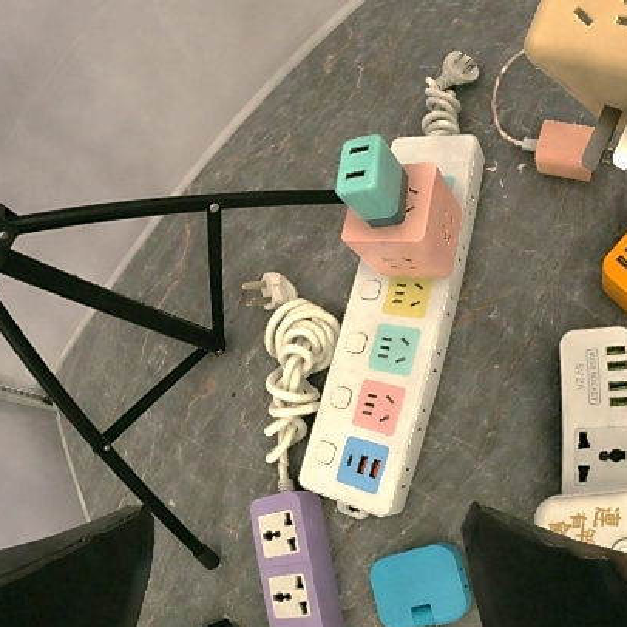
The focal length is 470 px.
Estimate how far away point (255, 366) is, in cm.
43.6
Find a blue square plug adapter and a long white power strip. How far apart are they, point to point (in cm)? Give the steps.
Blue square plug adapter: at (396, 581), depth ≈ 29.8 cm
Long white power strip: at (379, 425), depth ≈ 32.1 cm
Difference across the image ≈ 10.9 cm
Depth difference = 32.1 - 29.8 = 2.3 cm
Distance = √(difference across the image² + depth difference²) = √(10.9² + 2.3²) = 11.1 cm
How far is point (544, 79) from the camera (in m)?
0.339
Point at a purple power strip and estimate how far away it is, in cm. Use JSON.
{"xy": [314, 587], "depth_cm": 31.4}
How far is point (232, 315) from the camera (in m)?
0.469
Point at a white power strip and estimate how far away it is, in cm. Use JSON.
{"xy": [587, 454], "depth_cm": 24.1}
